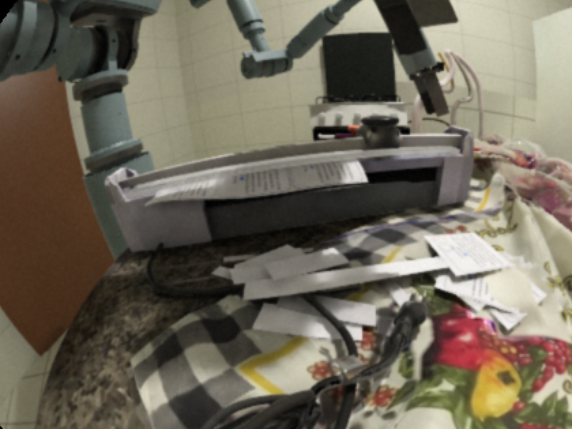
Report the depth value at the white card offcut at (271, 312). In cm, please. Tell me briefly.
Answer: 14.5 cm, roughly.
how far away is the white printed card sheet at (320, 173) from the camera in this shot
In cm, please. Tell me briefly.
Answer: That's 19.5 cm.
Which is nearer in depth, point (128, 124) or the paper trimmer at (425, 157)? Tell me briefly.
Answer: The paper trimmer at (425, 157) is closer.
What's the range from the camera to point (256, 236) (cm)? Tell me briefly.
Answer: Roughly 23.9 cm from the viewpoint.
